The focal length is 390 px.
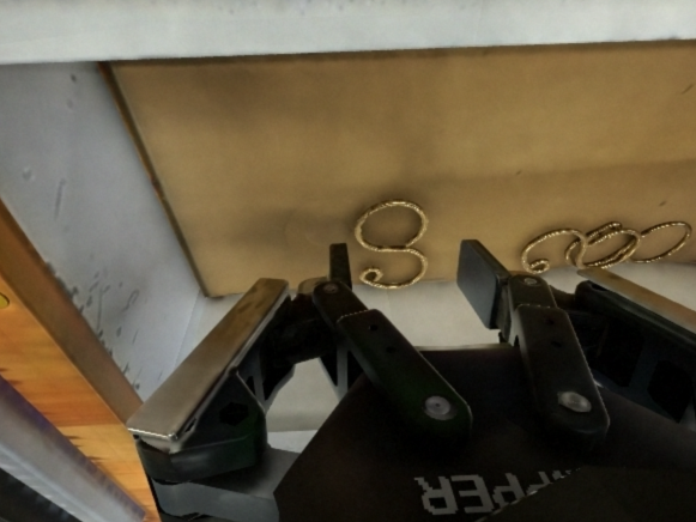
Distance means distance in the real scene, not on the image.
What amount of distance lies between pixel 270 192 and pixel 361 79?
64 millimetres

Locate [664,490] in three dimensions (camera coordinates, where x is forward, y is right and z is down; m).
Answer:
(0.039, 0.031, 0.022)

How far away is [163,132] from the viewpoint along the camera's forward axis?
0.489ft

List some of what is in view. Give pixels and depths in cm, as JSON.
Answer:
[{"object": "gold wire hook", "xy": [660, 226], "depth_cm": 22.1}]

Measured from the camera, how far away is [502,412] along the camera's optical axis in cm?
7.9

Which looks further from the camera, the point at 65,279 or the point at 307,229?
the point at 307,229

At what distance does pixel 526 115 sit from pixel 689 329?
0.099 metres

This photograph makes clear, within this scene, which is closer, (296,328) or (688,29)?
(688,29)

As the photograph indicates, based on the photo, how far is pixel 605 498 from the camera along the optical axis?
0.123 feet

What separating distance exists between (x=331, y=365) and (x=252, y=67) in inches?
4.21

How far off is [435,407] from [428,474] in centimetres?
1.1

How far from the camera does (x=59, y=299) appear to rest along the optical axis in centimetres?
10.6

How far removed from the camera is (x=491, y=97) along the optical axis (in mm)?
150

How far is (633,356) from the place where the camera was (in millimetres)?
113

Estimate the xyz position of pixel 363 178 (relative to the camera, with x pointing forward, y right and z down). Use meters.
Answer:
(0.175, 0.007, -0.037)

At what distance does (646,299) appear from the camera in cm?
10.5

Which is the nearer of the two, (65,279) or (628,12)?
(628,12)

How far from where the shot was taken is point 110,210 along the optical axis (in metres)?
0.133
